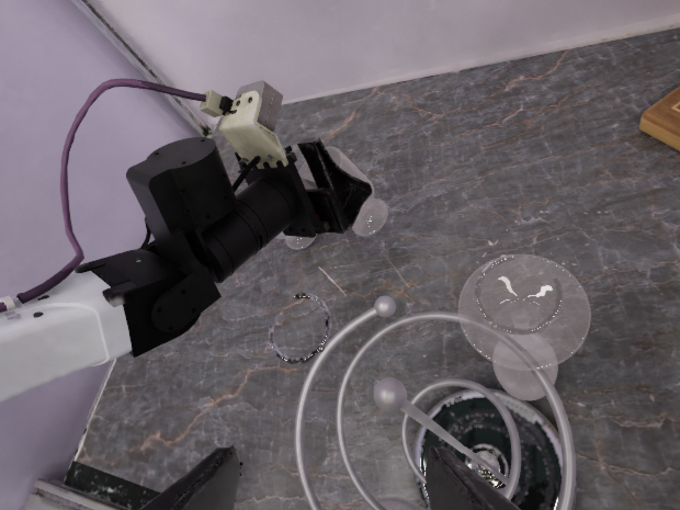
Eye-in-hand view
depth at the clear wine glass at (522, 294)	23.7cm
point-to-point distance the clear wine glass at (522, 294)–the spot at (347, 403)	31.8cm
the spot at (165, 350) distance from viewpoint	65.4cm
camera depth of the spot at (106, 477)	60.3cm
range to the spot at (294, 81)	80.4cm
